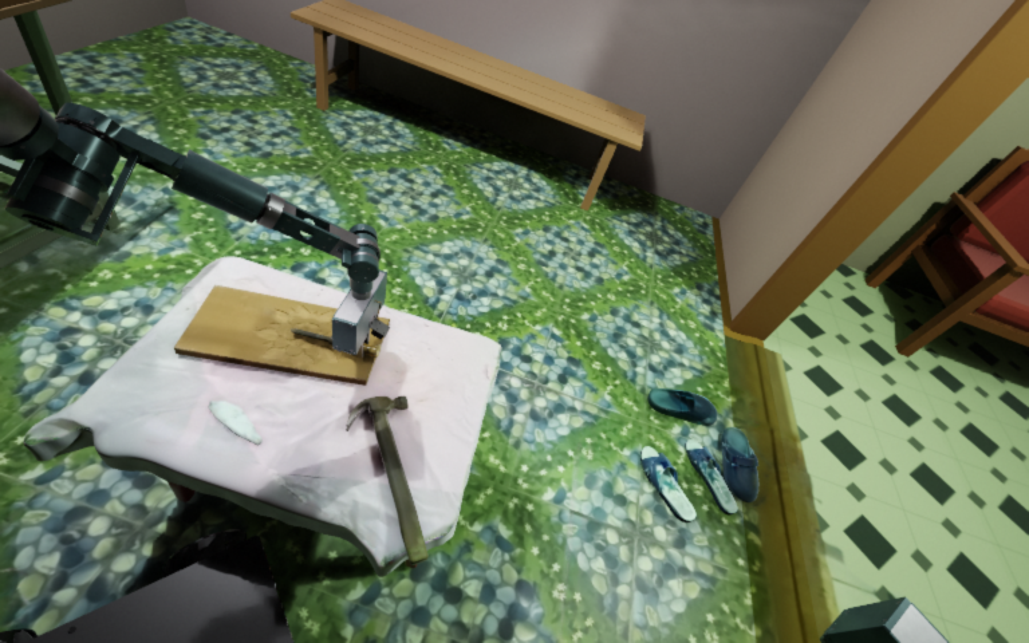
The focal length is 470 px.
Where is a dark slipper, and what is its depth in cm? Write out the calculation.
Position in the image: (657, 399)
Edges: (648, 394), (716, 414)
Size in pixels = √((716 − 648)² + (414 − 394)²) = 71 px
Physical size ≈ 25.7 cm
Distance = focal length × physical size / size in pixels = 470 × 25.7 / 71 = 170.1 cm
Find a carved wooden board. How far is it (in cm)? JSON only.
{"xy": [235, 331], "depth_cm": 94.5}
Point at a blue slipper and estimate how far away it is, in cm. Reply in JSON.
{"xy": [709, 472], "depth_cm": 159.4}
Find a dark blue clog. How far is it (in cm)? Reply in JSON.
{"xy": [736, 474], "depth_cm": 156.6}
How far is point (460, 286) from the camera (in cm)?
190.3
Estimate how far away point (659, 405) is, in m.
1.725
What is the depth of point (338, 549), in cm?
116.9
